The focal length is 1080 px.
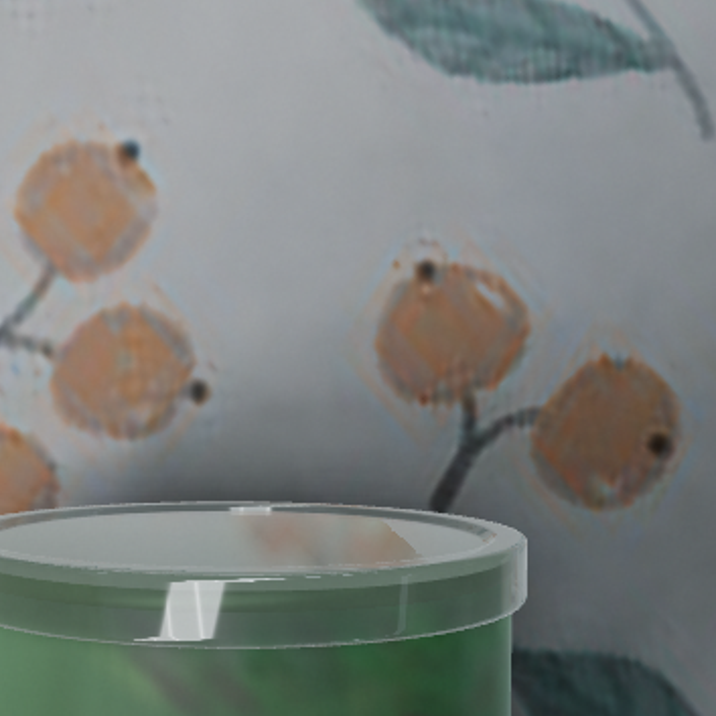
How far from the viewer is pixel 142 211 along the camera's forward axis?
6.59 inches

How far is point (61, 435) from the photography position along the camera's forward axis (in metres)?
0.164

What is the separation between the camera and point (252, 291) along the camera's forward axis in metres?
0.169

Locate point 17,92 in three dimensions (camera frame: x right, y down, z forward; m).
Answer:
(-0.053, -0.041, 0.166)

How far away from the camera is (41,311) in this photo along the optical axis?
6.49 inches

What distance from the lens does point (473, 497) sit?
171 millimetres

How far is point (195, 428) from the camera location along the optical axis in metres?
0.167

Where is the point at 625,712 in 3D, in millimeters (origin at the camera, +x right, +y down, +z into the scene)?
(42, 56, 172)

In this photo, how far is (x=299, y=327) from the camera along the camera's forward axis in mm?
169

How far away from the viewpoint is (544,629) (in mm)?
171

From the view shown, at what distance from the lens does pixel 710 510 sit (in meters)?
0.175
